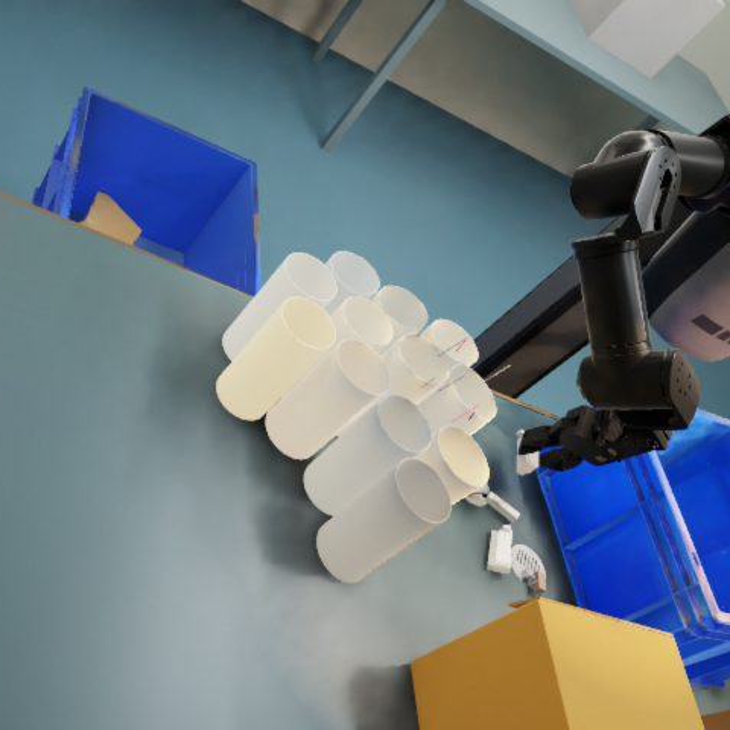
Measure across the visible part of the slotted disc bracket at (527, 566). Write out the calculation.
True span ≈ 8.7 cm
Edges: (516, 544), (541, 593)
Apparent span = √((541 − 516)² + (593 − 544)²) = 55 px
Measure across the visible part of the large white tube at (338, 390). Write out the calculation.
True span ≈ 19.8 cm
Edges: (278, 448), (378, 352)
Apparent span = √((378 − 278)² + (448 − 352)²) = 139 px
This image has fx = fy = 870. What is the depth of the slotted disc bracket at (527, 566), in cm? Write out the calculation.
Depth = focal length × true span / apparent span = 870 × 8.7 / 55 = 137.6 cm
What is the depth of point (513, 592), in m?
1.327
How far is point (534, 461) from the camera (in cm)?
141.2
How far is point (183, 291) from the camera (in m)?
1.323
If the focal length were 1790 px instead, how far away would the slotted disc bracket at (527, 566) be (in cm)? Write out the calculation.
Depth = focal length × true span / apparent span = 1790 × 8.7 / 55 = 283.1 cm
